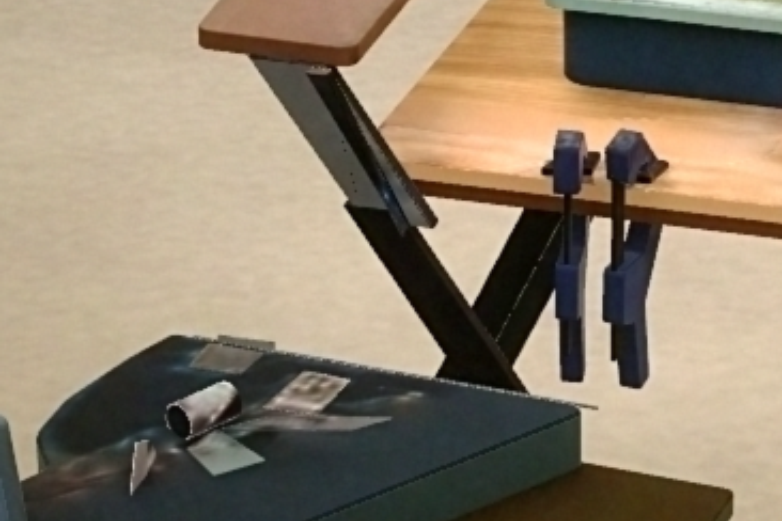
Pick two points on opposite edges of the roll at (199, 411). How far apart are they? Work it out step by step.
Actual span ≈ 5.0 cm
Opposite edges: (168, 426), (238, 394)
Span in pixels = √((238 − 168)² + (426 − 394)²) = 77 px
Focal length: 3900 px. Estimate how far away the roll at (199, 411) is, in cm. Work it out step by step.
Depth = focal length × actual span / span in pixels = 3900 × 5.0 / 77 = 253.2 cm
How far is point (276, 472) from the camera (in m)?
2.523
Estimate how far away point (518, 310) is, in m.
3.535
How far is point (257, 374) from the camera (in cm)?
265.0
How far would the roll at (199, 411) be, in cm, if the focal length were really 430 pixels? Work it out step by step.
Depth = focal length × actual span / span in pixels = 430 × 5.0 / 77 = 27.9 cm
